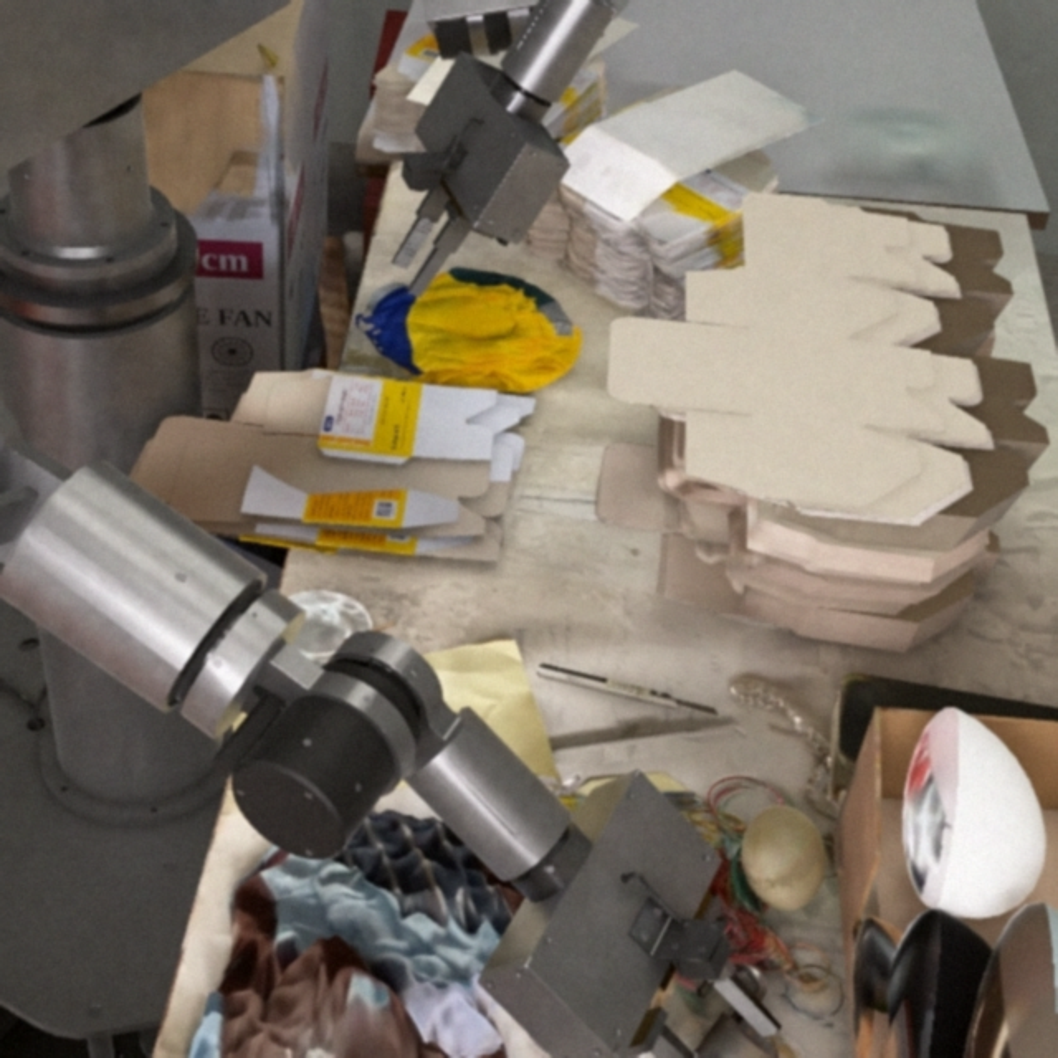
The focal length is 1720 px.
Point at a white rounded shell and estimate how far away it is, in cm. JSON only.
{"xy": [971, 777], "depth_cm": 93.2}
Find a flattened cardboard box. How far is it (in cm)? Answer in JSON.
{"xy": [367, 467], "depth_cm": 130.8}
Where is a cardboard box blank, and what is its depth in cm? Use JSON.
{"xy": [791, 386], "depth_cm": 120.3}
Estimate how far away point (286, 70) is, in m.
1.657
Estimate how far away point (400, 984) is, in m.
0.977
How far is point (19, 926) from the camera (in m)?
1.534
